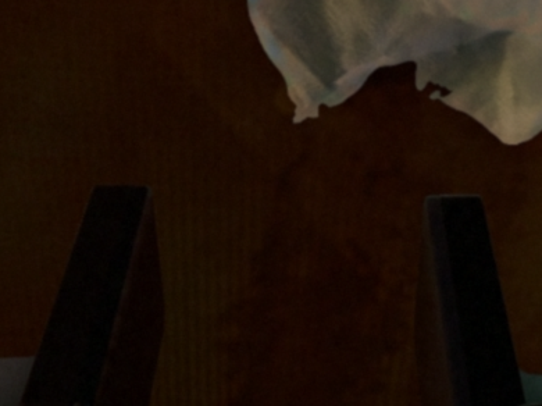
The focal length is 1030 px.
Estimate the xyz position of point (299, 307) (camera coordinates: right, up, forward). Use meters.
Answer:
(0.008, -0.027, 0.269)

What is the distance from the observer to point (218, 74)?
22.7 centimetres

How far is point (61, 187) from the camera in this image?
24.1cm

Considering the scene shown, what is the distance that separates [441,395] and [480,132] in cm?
15.0

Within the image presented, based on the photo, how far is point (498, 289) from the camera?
0.103 metres

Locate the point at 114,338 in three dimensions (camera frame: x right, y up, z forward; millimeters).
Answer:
(-15, -13, 101)

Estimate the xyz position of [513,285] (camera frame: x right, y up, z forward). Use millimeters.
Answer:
(65, -22, 272)

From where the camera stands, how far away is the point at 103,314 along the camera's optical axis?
0.101 metres

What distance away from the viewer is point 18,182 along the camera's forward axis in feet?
0.784

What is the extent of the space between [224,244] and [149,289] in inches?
5.27

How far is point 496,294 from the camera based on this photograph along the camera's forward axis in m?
0.102

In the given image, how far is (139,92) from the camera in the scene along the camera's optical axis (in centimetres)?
22.8

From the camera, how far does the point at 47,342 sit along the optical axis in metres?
0.098

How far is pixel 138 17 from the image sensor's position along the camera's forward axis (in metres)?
0.218
